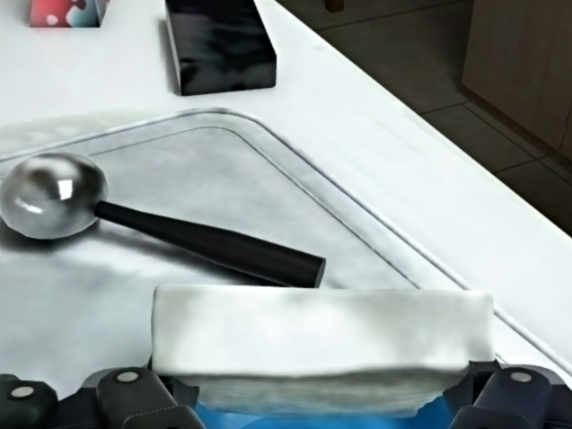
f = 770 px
Query: Need depth of the white sponge located at (227, 349) from the camera. Give it in millimeters.
Result: about 158 mm
Query: So how far away from us is the black box located at (209, 38) in this picture? Give it in millimeters.
Result: about 539 mm
Query: Estimate the real-world distance between the steel scoop located at (50, 188) and the black box located at (209, 38). Give it in millimeters.
Result: about 208 mm
Query: Please tell me the depth of the steel scoop located at (50, 188) as seen from the camera. Give it in millimeters.
Result: about 374 mm
